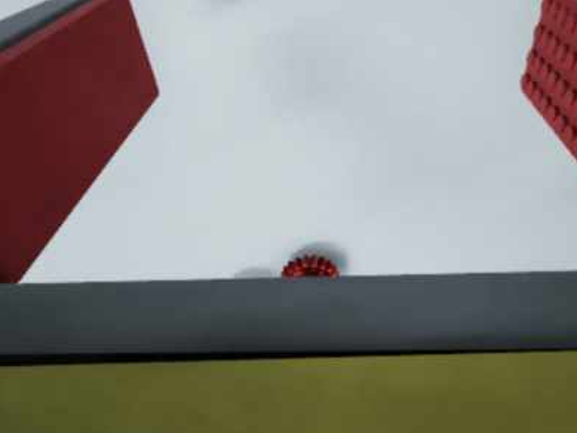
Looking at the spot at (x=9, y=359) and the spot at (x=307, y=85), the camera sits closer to the spot at (x=9, y=359).
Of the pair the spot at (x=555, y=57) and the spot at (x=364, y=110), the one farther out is the spot at (x=364, y=110).
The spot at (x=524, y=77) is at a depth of 0.084 m.
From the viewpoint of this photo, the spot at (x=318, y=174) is 0.149 m away.
